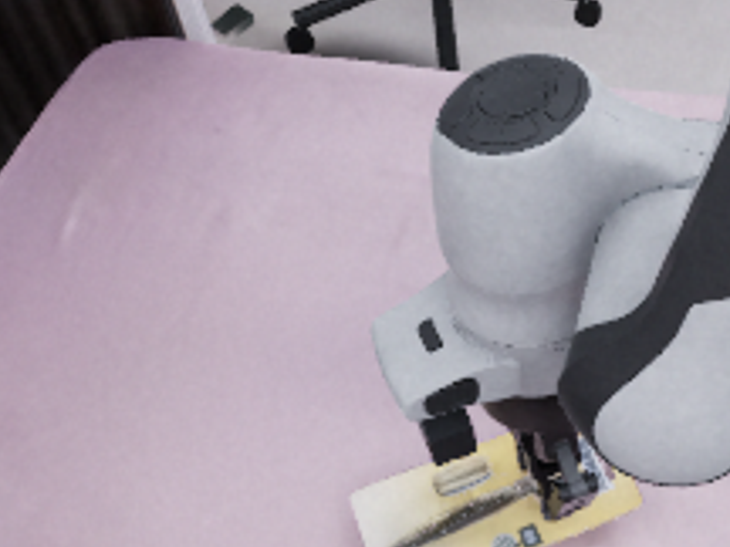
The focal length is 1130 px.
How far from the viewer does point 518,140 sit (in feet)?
1.602

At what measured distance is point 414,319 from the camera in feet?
2.041

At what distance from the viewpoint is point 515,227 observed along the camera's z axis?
20.14 inches

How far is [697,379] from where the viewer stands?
43.2 cm

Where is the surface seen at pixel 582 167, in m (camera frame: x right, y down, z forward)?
(0.097, -0.047, 0.497)

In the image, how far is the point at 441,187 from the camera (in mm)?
525

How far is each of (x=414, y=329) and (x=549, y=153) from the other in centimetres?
16.4

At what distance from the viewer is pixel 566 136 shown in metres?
0.486

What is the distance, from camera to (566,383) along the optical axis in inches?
18.78

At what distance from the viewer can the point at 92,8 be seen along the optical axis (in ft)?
4.283

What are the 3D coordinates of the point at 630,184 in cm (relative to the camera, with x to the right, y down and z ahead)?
(12.0, -4.1, 50.6)

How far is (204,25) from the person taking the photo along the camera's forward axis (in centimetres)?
131.3

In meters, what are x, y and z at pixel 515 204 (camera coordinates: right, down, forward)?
(0.067, -0.031, 0.502)
